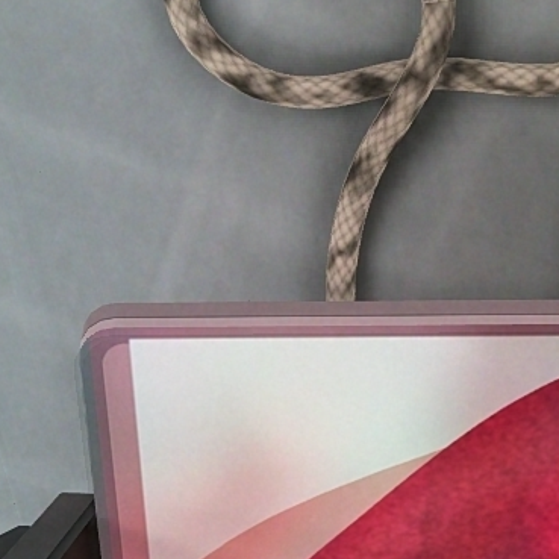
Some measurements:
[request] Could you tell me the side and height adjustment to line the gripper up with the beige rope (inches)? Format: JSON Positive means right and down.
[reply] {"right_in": 0.0, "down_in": -2.7}
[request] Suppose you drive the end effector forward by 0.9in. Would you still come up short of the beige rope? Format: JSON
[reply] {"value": true}
